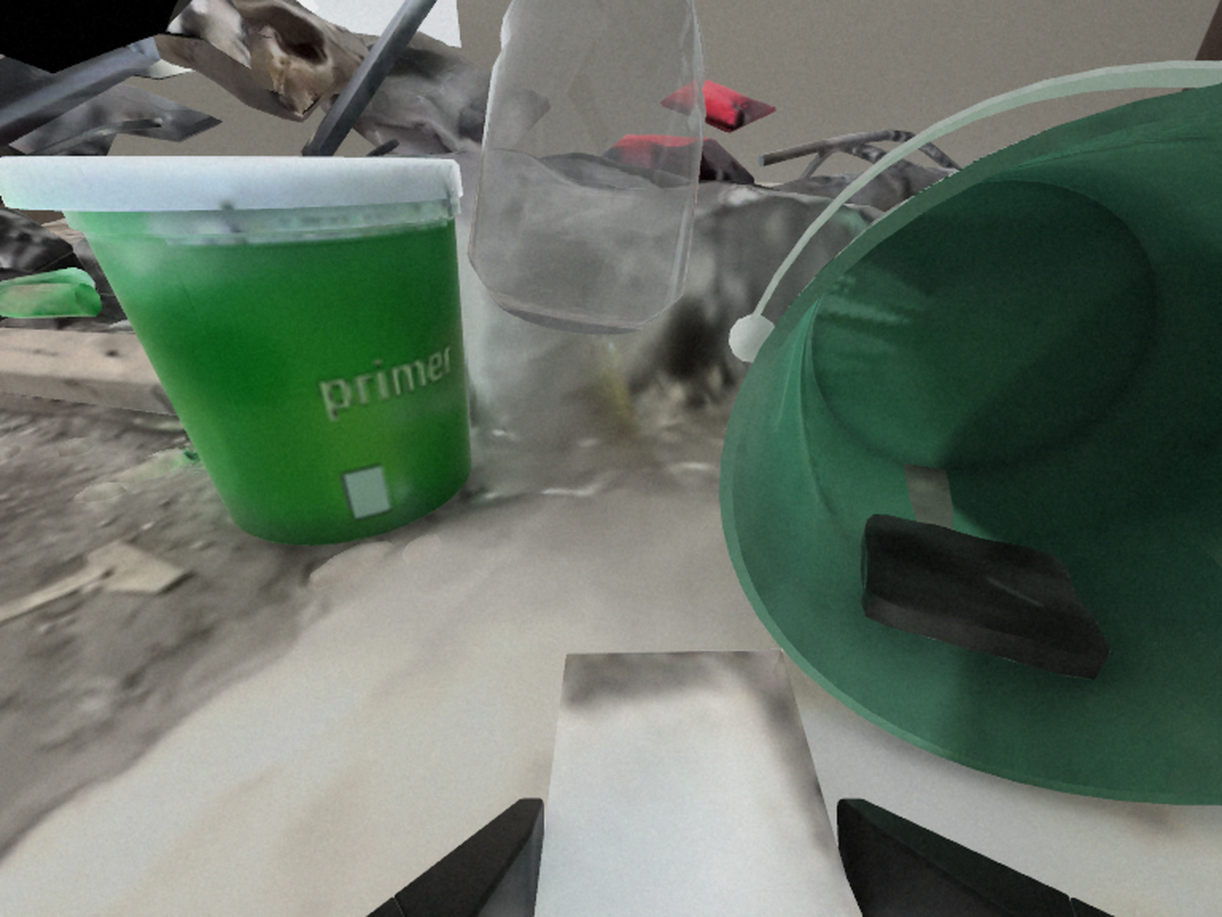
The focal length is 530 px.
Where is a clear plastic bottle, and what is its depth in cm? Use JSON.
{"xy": [567, 239], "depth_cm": 26.4}
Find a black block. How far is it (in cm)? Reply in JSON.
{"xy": [969, 596], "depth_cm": 19.3}
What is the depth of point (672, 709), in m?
0.099
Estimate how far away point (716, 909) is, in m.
0.079
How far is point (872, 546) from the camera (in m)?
0.217
